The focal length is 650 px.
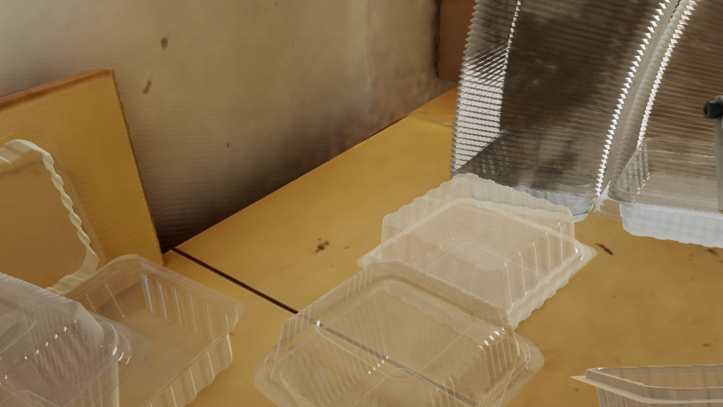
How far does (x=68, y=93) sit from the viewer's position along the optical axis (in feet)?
1.178

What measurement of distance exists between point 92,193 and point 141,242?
0.051 metres

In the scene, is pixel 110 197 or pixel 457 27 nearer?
pixel 110 197

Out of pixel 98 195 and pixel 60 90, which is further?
pixel 98 195

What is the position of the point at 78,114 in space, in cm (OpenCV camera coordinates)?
(-16.0, -5.0, 36.7)

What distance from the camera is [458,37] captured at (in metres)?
0.692

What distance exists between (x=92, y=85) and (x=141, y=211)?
0.286 ft

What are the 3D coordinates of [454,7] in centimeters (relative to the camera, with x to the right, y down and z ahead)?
(9.8, -20.6, 68.3)

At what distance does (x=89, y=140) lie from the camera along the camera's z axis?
37.6cm

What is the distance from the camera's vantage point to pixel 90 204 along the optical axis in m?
0.387

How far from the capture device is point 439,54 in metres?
0.718

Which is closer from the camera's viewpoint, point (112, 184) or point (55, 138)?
point (55, 138)

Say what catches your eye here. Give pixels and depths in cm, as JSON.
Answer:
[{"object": "yellow-brown board", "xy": [96, 138], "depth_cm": 37.9}]

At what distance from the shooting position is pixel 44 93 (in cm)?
34.9

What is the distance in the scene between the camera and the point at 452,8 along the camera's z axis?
2.250 feet

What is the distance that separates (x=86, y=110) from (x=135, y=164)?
1.85 inches

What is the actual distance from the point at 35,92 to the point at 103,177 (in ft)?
0.210

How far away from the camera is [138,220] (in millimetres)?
416
